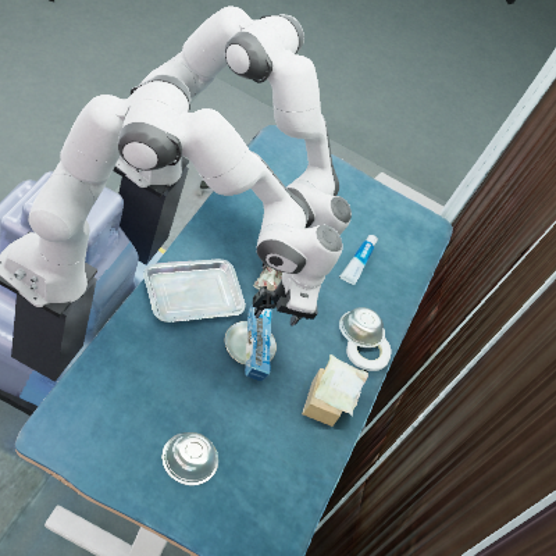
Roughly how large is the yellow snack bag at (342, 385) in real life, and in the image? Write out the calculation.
Real size ~ 10.6 cm
Edge pixels: (321, 376), (359, 393)
Size in pixels = sqrt((359 - 321)**2 + (393 - 376)**2) = 42 px
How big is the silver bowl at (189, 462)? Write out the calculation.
Real size ~ 12.5 cm
Edge pixels: (162, 458), (218, 458)
Size in pixels = 218 - 162 = 56 px
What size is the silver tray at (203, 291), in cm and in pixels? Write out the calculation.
Real size ~ 24.5 cm
Edge pixels: (149, 294), (238, 285)
Size in pixels = sqrt((238 - 149)**2 + (294 - 285)**2) = 89 px
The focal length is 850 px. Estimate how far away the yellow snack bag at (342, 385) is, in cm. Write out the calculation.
Distance = focal length * real size / size in pixels = 850 * 10.6 / 42 = 214.5 cm
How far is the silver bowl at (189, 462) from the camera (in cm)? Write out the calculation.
Distance = focal length * real size / size in pixels = 850 * 12.5 / 56 = 189.7 cm
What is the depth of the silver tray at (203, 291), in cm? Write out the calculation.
Distance = focal length * real size / size in pixels = 850 * 24.5 / 89 = 234.0 cm
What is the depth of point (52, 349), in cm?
222.6
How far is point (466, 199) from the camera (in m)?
2.643
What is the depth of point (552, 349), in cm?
144.1
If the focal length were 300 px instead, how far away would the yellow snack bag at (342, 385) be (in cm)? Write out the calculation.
Distance = focal length * real size / size in pixels = 300 * 10.6 / 42 = 75.7 cm
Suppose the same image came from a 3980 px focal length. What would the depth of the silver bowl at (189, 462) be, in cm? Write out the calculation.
Distance = focal length * real size / size in pixels = 3980 * 12.5 / 56 = 888.4 cm
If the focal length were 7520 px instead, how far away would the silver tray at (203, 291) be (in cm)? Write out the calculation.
Distance = focal length * real size / size in pixels = 7520 * 24.5 / 89 = 2070.1 cm
